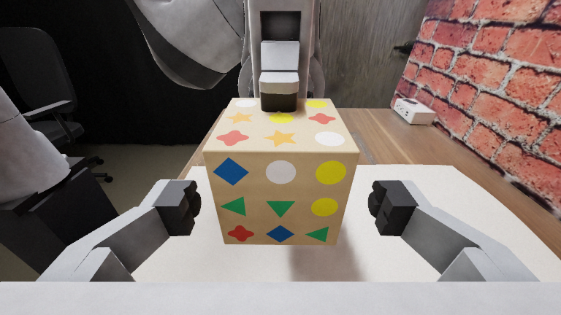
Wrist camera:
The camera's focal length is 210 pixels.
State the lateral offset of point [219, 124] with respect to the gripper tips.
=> left: 27 mm
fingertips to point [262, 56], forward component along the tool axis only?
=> 47 mm
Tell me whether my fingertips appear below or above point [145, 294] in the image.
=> above
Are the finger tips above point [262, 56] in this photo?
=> no
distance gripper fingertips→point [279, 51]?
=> 71 mm
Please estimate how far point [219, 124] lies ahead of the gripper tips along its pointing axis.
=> 8 mm
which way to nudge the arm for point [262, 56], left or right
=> left
